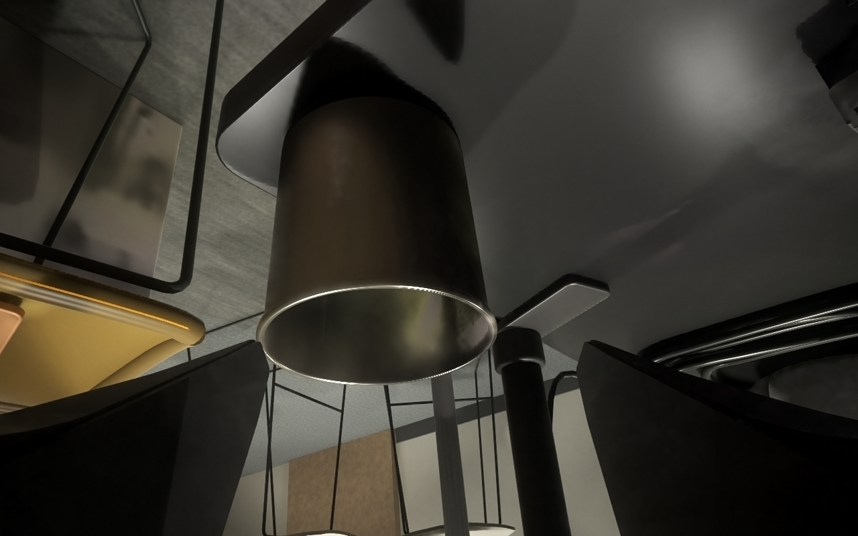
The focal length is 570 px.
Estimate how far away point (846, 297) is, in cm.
30.6
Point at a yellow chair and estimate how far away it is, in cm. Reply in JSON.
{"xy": [88, 344], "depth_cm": 56.6}
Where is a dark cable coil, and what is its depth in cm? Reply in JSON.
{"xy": [740, 335], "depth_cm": 32.9}
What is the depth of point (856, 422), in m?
0.066
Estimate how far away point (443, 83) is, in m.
0.173
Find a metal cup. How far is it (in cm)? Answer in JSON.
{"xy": [398, 236], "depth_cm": 14.1}
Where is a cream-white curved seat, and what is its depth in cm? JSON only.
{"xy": [478, 529], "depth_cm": 192.5}
